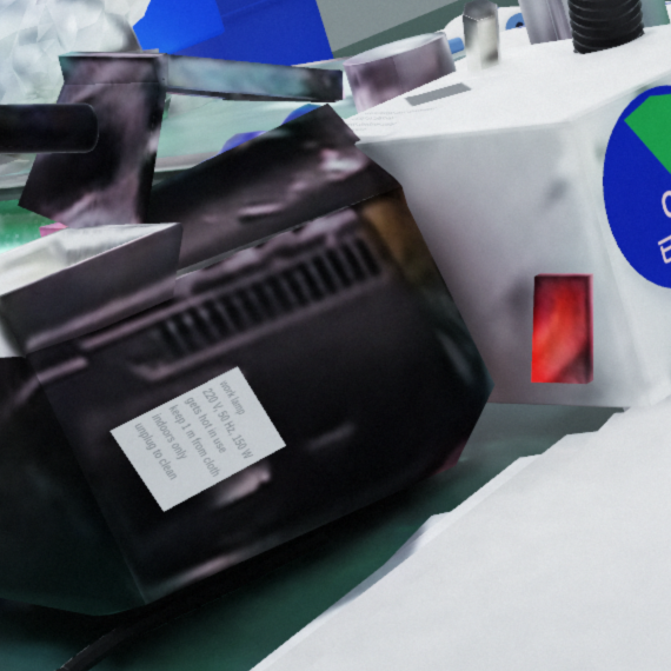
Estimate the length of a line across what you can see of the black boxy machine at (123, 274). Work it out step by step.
Actual size ~ 15.9 cm
Endpoints: (47, 103), (251, 557)
Apparent size = sqrt((251 - 47)**2 + (557 - 103)**2) = 498 px
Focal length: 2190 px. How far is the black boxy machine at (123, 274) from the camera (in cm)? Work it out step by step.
Depth = focal length * actual size / apparent size = 2190 * 15.9 / 498 = 69.9 cm
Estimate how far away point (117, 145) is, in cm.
71.2
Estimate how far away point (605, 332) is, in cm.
68.7
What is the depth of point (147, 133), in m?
0.702
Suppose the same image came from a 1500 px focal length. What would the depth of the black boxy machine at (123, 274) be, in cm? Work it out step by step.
Depth = focal length * actual size / apparent size = 1500 * 15.9 / 498 = 47.9 cm
